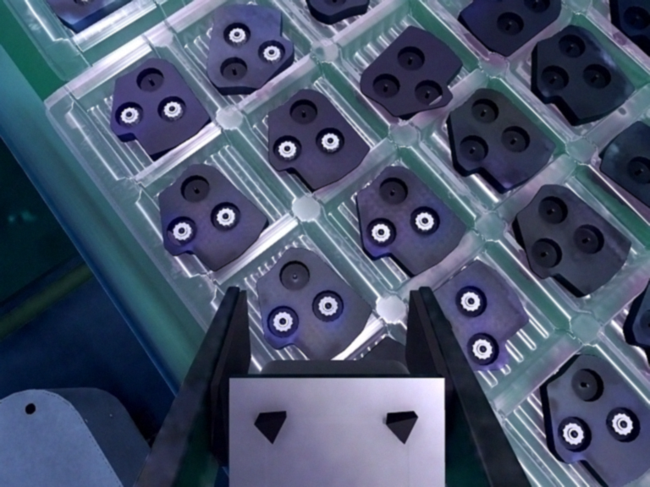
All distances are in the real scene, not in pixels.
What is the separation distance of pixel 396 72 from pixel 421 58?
1.7 centimetres

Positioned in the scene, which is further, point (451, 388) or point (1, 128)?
point (1, 128)

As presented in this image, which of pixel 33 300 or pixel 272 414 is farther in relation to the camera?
pixel 33 300

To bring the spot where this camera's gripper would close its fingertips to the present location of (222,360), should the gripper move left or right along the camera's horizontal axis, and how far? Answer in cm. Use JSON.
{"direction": "left", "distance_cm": 3.0}

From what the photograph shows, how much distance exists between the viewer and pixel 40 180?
0.784 feet

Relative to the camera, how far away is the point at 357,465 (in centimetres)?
6.3

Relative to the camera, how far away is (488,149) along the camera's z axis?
0.757 ft

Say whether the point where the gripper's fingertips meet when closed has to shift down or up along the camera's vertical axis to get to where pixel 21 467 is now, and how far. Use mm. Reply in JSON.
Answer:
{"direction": "down", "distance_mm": 234}

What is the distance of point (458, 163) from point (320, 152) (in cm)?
6.3

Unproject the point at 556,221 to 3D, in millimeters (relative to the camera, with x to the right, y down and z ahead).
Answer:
(103, -10, 226)

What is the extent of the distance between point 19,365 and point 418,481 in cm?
109.1

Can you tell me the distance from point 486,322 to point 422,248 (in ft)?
0.132

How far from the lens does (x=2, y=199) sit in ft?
2.826

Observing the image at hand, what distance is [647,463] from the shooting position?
0.196 meters

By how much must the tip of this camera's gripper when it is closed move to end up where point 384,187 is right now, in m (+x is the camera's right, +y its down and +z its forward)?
(0.026, -0.054, 0.050)

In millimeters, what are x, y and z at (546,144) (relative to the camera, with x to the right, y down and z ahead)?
(101, -46, 231)

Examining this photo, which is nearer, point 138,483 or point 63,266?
point 138,483

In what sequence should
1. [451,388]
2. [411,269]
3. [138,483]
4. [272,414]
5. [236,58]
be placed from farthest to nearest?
[236,58]
[411,269]
[451,388]
[138,483]
[272,414]

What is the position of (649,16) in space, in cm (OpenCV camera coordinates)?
(16.0, -11.2, 24.9)

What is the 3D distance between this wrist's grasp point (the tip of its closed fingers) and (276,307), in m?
0.039

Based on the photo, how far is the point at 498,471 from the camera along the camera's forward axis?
0.102 m

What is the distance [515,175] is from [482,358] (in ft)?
0.272

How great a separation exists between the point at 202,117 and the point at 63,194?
0.246ft

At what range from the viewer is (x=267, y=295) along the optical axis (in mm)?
214

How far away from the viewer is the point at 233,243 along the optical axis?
0.220 m

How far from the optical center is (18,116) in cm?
24.8

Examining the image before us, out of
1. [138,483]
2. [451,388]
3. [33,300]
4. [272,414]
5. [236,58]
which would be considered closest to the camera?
[272,414]
